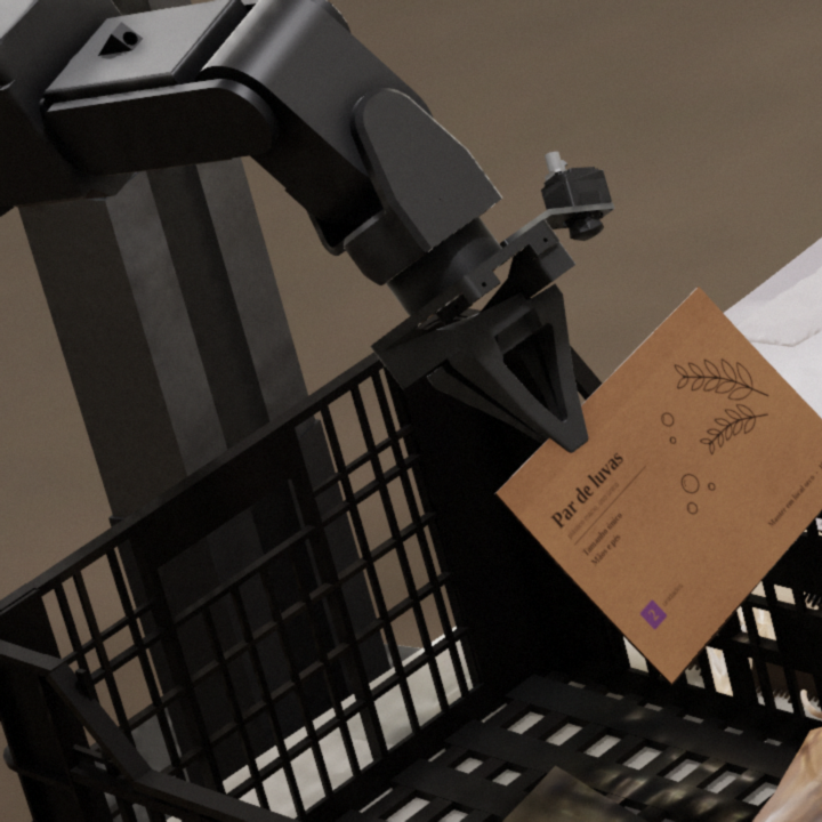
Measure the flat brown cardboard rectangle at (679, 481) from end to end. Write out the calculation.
Real size ≈ 12.7 cm
Opposite edges: (591, 394), (770, 570)
Size in the image = √((770 - 591)² + (570 - 394)²) = 251 px
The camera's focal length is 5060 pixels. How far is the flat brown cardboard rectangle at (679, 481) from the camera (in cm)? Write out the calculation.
Distance from the camera = focal length × real size / size in the image = 5060 × 12.7 / 251 = 256.0 cm
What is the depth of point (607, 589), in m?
2.48
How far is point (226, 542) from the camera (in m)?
3.38
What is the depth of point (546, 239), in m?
2.47
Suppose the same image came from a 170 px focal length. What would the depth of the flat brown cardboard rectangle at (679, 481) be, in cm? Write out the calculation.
Distance from the camera = focal length × real size / size in the image = 170 × 12.7 / 251 = 8.6 cm
